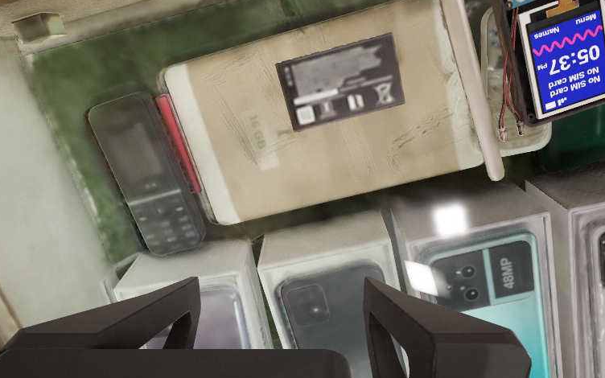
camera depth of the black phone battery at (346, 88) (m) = 0.20
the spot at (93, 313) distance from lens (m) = 0.11
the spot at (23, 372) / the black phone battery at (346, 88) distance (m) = 0.16
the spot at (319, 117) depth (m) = 0.21
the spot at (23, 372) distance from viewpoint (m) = 0.08
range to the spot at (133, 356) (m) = 0.09
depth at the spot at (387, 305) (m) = 0.13
